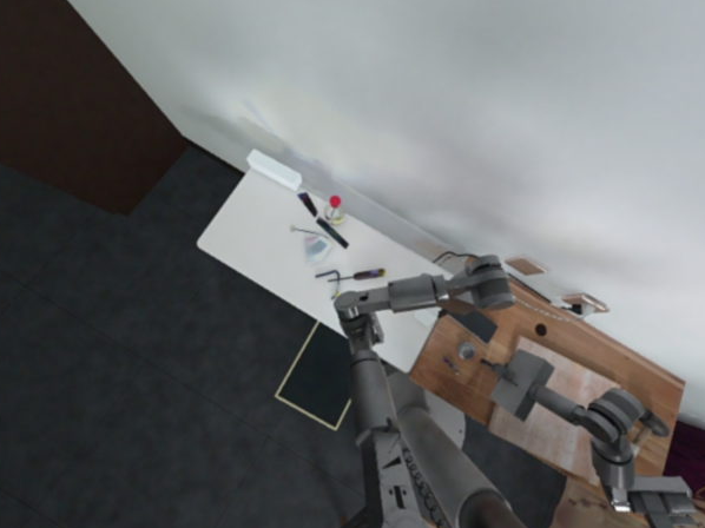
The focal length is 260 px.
<question>what is distance of the white box located at <290, 177> to the camera
Measure in cm. No need to be exact. Reply in plain English.</question>
<answer>Estimated at 90 centimetres.</answer>
<question>If you measured straight from the surface at <459, 347> to the white box located at <290, 177> with a ruler, what would you get? Measure in cm. No need to be exact. Reply in plain English.</question>
<answer>Around 82 centimetres, point to point.</answer>
<question>Could you estimate how far the surface at <193, 146> is from the camera? Measure in cm. No need to be exact. Reply in plain English.</question>
<answer>170 centimetres or so.</answer>
<question>How far away does the wall socket located at <570, 298> sit from the point where this was shot? Measure in cm. No need to be exact. Reply in plain English.</question>
<answer>82 centimetres.</answer>
<question>How far away does the surface at <578, 416> sit from the point where this was shot? Measure in cm. No need to be exact. Reply in plain English.</question>
<answer>Roughly 54 centimetres.</answer>
<question>Which is the more distant of the surface at <129, 144> and the surface at <459, 347>? Reply in plain English.</question>
<answer>It would be the surface at <129, 144>.</answer>
<question>Which has the larger depth value, the surface at <165, 118> or the surface at <13, 165>? Reply in plain English.</question>
<answer>The surface at <165, 118> sits farther back.</answer>
<question>What's the depth of the surface at <4, 47> in this frame? Measure in cm. No need to be exact. Reply in plain English.</question>
<answer>The depth is 88 centimetres.</answer>
